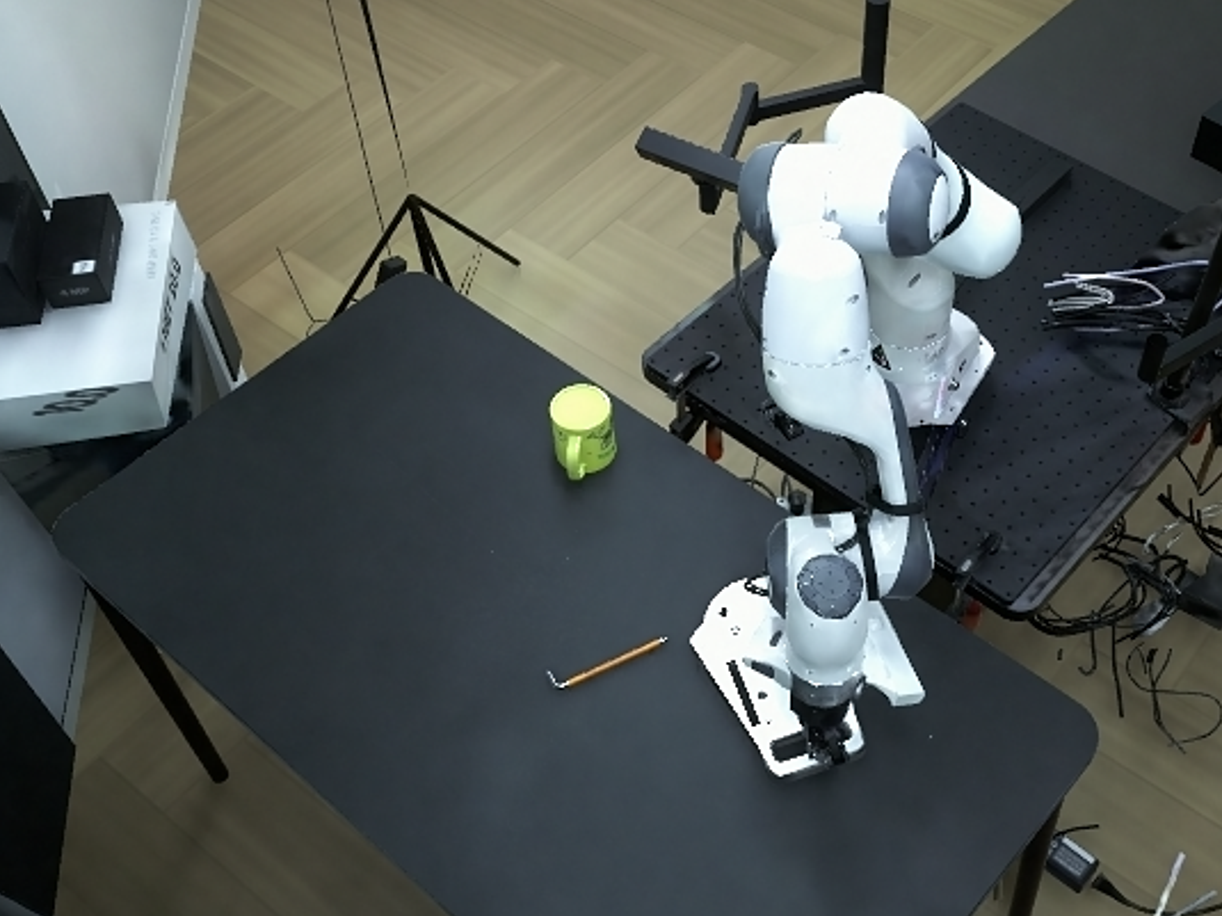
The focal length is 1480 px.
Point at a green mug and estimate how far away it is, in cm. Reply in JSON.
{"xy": [592, 453], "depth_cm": 206.5}
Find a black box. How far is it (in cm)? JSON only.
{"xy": [71, 268], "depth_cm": 244.8}
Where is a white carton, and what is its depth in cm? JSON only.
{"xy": [62, 359], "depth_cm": 241.4}
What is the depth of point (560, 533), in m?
2.032
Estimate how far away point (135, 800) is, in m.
2.621
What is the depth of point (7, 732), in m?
2.406
